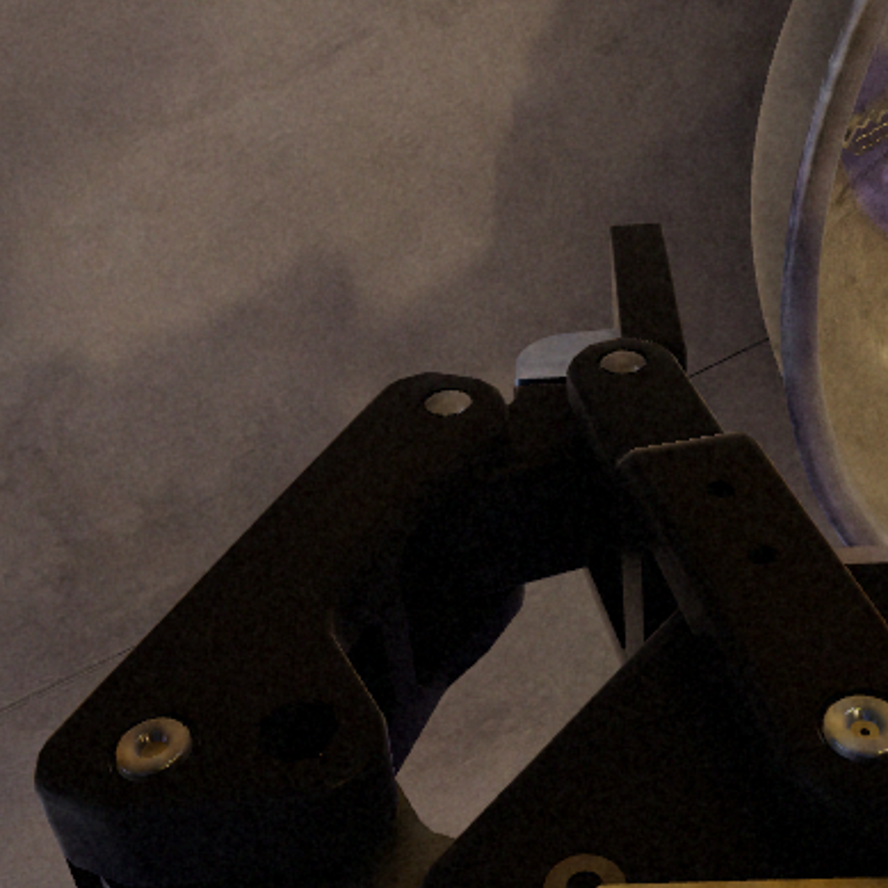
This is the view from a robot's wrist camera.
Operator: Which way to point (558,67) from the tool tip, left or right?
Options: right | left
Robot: left
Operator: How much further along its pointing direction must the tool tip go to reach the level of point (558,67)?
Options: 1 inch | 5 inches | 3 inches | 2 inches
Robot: 3 inches
